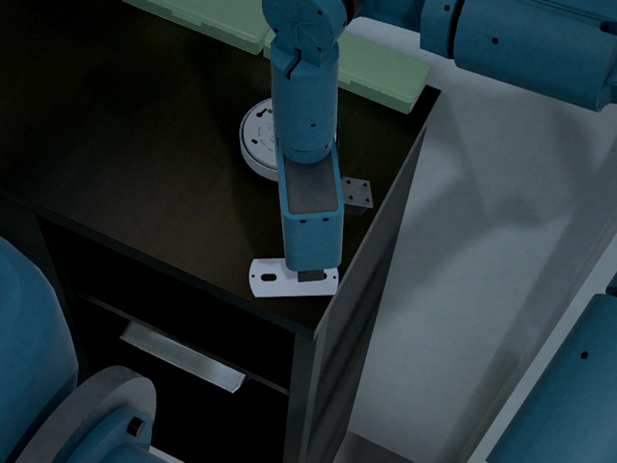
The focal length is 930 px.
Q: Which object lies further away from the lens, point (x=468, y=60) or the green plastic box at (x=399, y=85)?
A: the green plastic box at (x=399, y=85)
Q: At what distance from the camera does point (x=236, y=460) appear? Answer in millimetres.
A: about 1688 millimeters
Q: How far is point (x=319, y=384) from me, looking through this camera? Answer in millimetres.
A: about 1162 millimeters
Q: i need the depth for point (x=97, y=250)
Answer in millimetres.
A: about 1222 millimeters
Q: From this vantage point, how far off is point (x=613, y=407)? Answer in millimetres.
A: about 518 millimeters
